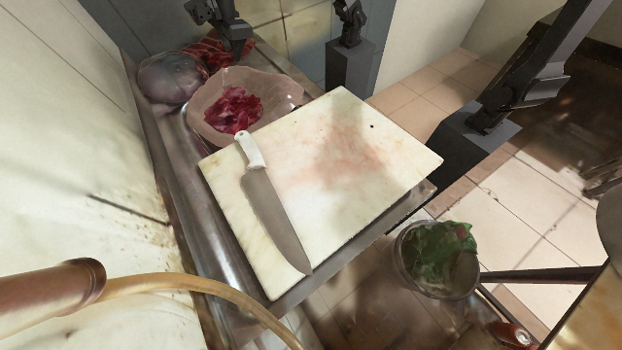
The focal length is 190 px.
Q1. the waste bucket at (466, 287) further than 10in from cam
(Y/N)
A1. Y

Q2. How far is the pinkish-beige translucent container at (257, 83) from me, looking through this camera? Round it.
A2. roughly 26in

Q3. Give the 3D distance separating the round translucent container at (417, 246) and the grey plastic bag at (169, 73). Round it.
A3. roughly 45in

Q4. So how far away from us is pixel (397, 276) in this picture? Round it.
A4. roughly 37in

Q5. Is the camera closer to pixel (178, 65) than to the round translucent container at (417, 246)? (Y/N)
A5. Y

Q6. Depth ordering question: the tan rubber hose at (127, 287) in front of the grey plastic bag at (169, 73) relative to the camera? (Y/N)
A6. Y

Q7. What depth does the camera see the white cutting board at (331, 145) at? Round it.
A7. roughly 20in

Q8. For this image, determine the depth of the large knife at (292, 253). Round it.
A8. roughly 14in

